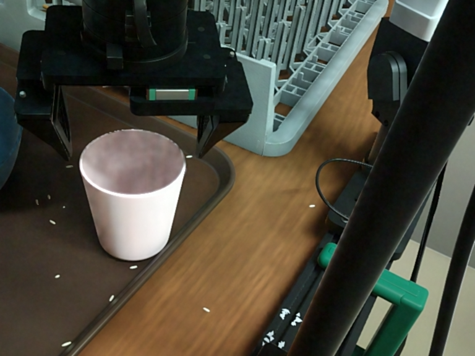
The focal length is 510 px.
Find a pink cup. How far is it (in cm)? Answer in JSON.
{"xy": [151, 176], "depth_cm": 42.4}
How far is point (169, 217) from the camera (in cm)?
39.1
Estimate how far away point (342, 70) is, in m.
0.677
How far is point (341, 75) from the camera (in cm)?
68.3
